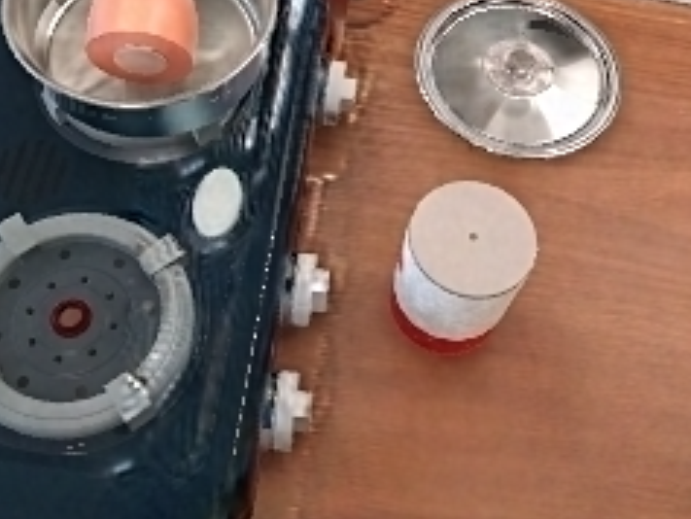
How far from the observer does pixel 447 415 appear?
1.079 feet

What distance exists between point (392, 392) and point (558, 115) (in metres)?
0.154

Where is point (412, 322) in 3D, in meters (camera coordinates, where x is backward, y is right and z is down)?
(-0.323, 0.025, 0.024)

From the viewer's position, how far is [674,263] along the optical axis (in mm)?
363

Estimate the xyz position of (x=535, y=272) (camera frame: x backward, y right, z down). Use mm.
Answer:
(-357, 80, 5)

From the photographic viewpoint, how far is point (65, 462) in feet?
0.892

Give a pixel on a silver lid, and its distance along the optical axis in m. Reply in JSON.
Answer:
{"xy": [552, 88], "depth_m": 0.393}

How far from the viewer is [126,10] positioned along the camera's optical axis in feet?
0.932

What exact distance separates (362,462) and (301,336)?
0.178 feet

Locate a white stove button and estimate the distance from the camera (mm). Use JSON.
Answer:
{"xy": [217, 193], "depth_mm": 312}

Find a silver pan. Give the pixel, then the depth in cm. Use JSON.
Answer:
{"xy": [45, 45], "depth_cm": 32.4}

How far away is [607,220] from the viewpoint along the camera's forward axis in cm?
37.0

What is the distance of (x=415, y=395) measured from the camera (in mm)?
331

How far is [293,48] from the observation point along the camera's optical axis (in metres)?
0.345

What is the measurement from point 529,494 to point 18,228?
208 millimetres

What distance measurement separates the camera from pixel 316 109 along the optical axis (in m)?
0.356

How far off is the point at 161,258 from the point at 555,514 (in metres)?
0.171

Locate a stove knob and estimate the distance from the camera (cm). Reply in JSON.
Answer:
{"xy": [290, 421], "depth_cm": 29.4}
